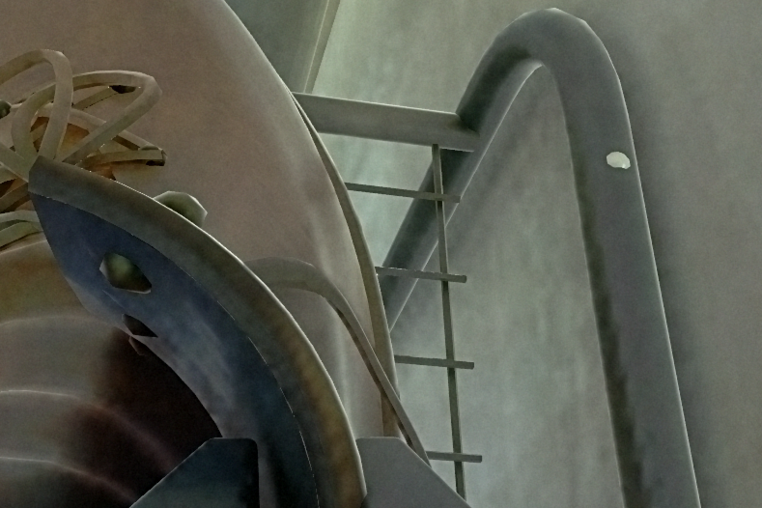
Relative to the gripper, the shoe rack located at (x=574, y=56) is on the right.
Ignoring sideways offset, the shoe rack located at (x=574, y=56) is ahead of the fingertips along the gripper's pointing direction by 195 mm.
